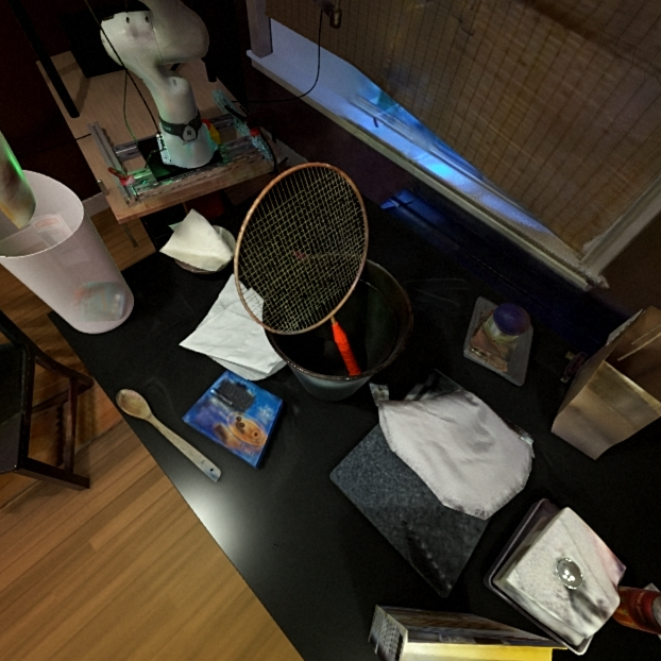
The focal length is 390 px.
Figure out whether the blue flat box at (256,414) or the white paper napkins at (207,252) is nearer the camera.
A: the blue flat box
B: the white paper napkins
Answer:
A: the blue flat box
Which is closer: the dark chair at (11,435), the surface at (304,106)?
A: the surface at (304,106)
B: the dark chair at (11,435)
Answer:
B: the dark chair at (11,435)
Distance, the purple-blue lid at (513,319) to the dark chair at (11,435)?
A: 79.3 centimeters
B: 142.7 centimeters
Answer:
B: 142.7 centimeters
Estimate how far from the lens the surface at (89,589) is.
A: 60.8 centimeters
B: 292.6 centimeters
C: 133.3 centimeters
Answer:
C: 133.3 centimeters
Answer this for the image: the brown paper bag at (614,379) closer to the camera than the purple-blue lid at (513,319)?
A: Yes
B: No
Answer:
A: Yes
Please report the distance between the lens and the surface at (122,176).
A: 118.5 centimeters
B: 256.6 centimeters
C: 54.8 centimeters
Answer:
A: 118.5 centimeters
